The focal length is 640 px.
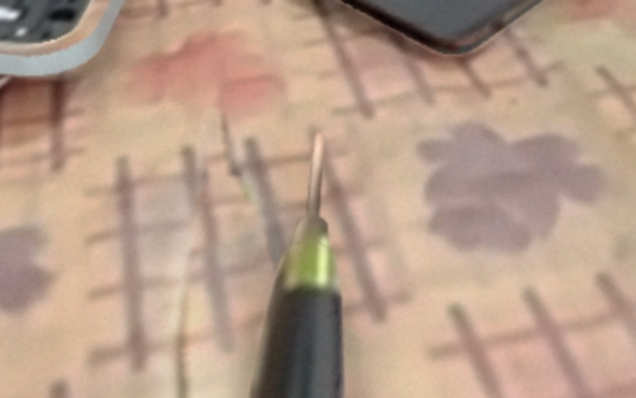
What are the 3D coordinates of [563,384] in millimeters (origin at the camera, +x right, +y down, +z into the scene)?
(39, 30, 102)

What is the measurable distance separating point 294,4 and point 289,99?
3.9cm

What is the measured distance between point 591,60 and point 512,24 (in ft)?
0.07

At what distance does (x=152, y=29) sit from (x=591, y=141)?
10.9 cm

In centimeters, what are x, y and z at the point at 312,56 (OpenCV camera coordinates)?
(-0.2, -3.4, 16.1)

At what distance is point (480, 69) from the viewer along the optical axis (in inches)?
6.23

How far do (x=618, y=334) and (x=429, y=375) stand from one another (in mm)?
34

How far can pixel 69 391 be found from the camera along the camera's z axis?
0.10 metres

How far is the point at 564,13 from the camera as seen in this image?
175mm

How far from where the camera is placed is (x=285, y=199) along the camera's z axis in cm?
12.9

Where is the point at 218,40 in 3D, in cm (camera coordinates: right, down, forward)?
(-2.5, -3.9, 16.6)

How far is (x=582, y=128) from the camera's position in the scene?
14.4cm

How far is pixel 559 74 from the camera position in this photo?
157 mm

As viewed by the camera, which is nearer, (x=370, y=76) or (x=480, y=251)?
(x=480, y=251)

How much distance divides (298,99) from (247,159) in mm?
22

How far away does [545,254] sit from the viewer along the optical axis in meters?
0.12

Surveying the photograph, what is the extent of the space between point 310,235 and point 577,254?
50mm

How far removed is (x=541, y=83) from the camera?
0.15 metres

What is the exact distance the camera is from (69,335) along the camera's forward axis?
0.11 metres
